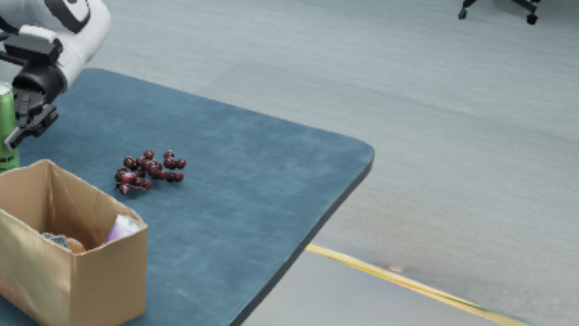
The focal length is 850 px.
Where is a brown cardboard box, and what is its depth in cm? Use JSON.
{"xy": [84, 300], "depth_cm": 114.6}
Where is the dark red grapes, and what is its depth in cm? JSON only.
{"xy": [129, 163], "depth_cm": 151.5}
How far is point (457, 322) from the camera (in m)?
2.445
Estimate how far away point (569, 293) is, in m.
2.582
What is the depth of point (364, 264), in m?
2.662
